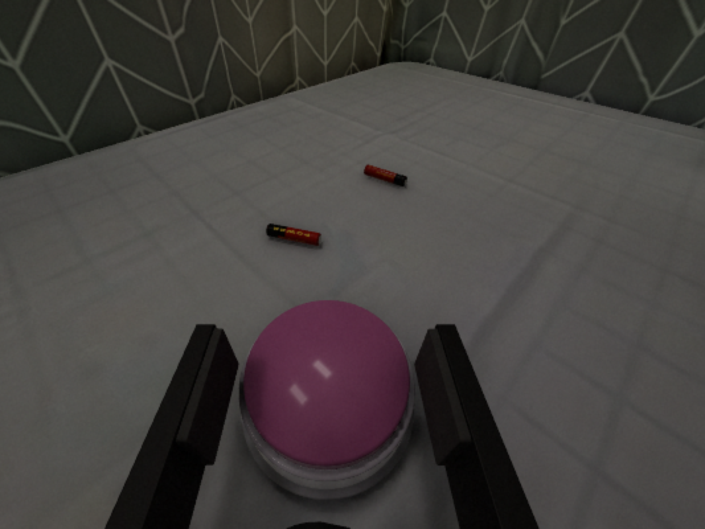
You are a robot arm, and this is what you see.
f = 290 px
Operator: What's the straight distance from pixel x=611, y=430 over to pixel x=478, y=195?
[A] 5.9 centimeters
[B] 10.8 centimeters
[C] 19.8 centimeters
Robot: C
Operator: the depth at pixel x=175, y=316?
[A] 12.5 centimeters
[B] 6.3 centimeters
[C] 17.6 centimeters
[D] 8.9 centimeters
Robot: C
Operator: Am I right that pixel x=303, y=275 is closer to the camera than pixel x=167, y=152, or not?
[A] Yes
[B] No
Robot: A
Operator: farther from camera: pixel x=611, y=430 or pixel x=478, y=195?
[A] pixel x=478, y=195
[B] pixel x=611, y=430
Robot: A
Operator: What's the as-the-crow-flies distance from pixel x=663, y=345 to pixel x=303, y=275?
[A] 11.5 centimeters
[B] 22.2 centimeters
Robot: B
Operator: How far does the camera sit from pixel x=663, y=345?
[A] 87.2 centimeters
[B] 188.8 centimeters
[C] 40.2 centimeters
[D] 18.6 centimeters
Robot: D
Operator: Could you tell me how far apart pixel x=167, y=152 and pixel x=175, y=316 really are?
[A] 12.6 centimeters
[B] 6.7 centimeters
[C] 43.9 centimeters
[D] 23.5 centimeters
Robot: D
